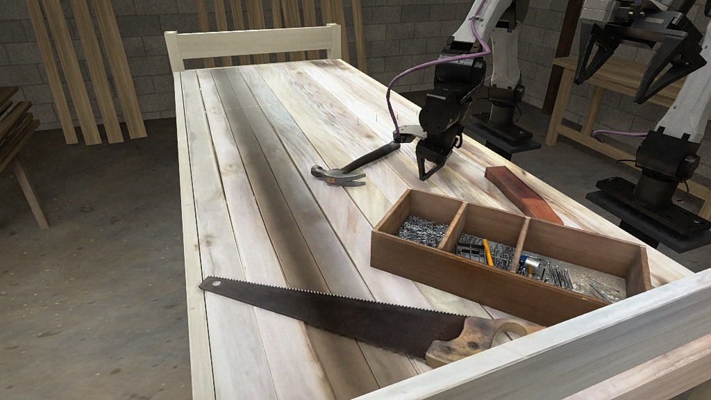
The reddish brown wooden block at pixel 497,173 further away than the hand saw at pixel 428,344?
yes

How far into the scene is the brown wooden compartmented box at pixel 580,246, counting from the camera in inches?
26.3

Let me know the depth of the point at 506,334. Give it in inches.
22.5

I need the depth offset of the point at 175,351 relative to the point at 537,266, please. Give it in inches.
52.1

Estimate how far from the lens the point at 251,147 is. Give it in inches.
43.7

distance from camera to the point at 139,360 in inches?
75.6

Calculate the distance from the hand saw at pixel 428,344 to the brown wooden compartmented box at pixel 580,246. Give it in inches.
12.6

How far does the camera sit from the point at 471,141 in inches?
45.4

